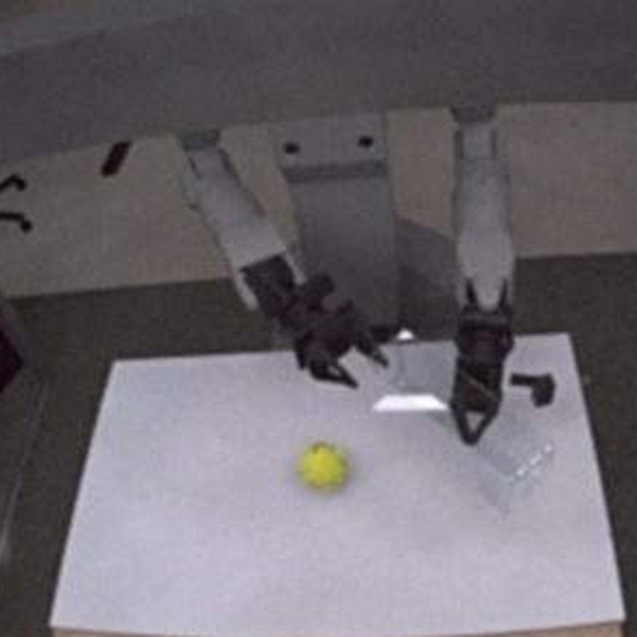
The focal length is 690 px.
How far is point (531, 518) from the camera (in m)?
0.921
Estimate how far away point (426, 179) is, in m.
2.575
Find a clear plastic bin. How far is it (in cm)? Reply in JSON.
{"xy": [500, 448], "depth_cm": 74.6}
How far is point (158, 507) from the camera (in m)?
0.983
